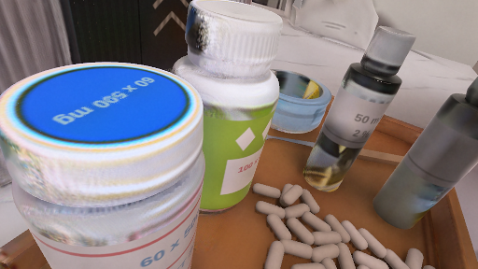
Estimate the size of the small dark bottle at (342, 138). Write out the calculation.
True size: about 8.6 cm
Edges: (317, 189), (376, 72)
Size in the image = sqrt((376 - 317)^2 + (189 - 72)^2) = 131 px
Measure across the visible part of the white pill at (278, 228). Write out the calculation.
True size: about 1.7 cm
Edges: (269, 214), (286, 239)
Size in the image = sqrt((286 - 269)^2 + (239 - 214)^2) = 30 px
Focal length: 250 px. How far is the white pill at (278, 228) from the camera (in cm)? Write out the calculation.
Depth = focal length * true size / size in the image = 250 * 1.7 / 30 = 14.2 cm
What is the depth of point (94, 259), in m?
0.064
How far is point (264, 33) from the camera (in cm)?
9.4
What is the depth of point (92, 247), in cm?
6.1
